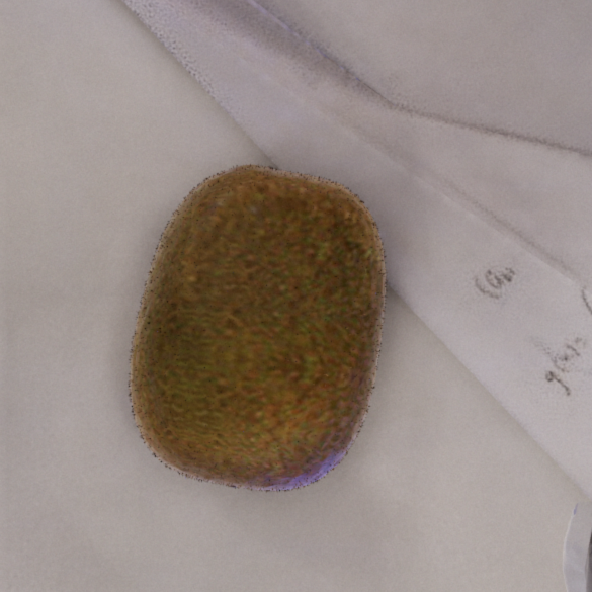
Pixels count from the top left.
1. Forward distance along the gripper's axis, fingertips to the brown kiwi?
4.2 cm
2. how much do we shift the wrist sideways to center the fingers on the brown kiwi
Right: 0.8 cm
3. Please find the distance between the point at 422,150 and the gripper's fingertips.
11.9 cm
